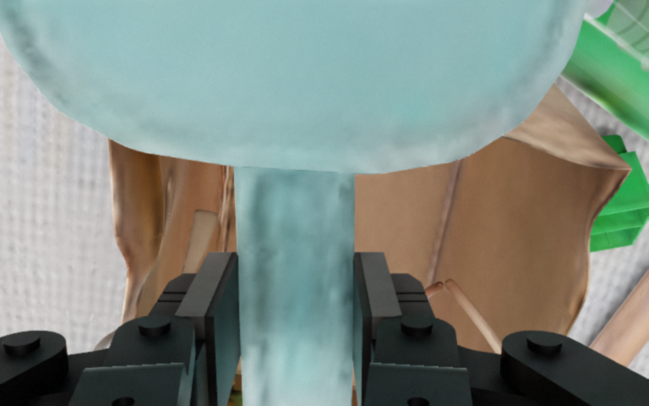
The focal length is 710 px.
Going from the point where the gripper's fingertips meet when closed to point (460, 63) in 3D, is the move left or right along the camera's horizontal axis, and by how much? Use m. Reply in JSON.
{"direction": "right", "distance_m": 0.033}

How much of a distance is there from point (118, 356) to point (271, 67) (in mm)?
67

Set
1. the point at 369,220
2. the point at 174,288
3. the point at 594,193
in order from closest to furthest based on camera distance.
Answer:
the point at 174,288 → the point at 594,193 → the point at 369,220

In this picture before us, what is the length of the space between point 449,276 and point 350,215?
33.2 centimetres

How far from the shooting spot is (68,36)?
0.464ft

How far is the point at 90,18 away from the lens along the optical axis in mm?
141

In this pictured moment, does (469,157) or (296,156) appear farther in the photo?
(469,157)

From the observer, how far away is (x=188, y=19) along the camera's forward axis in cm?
14.1

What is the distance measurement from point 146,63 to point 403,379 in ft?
0.289

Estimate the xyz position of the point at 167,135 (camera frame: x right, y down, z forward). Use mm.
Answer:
(-32, -14, 143)

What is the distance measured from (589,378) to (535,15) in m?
0.077

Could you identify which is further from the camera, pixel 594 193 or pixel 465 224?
pixel 465 224

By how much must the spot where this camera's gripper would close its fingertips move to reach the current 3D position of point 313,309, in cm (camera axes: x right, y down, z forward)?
(0.4, 0.1, 0.0)

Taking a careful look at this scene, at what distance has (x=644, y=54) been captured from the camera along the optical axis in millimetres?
401

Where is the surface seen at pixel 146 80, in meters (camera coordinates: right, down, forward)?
(-0.036, -0.025, 0.142)

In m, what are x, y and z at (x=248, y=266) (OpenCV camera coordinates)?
(-0.016, 0.013, 0.146)

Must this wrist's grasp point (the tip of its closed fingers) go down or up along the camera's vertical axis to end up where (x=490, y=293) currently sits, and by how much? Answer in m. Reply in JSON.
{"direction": "down", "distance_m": 0.024}

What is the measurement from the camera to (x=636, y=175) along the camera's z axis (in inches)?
17.78

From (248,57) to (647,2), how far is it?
0.337 metres

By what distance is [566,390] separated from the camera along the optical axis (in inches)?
3.61

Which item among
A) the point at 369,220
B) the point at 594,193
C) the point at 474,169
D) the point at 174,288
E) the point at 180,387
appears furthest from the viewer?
the point at 369,220

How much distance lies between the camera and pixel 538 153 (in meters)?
0.316

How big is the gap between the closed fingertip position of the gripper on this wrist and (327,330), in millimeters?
8

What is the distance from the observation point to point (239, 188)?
5.68 inches

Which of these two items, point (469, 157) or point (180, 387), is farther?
point (469, 157)

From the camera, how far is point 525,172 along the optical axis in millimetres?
334
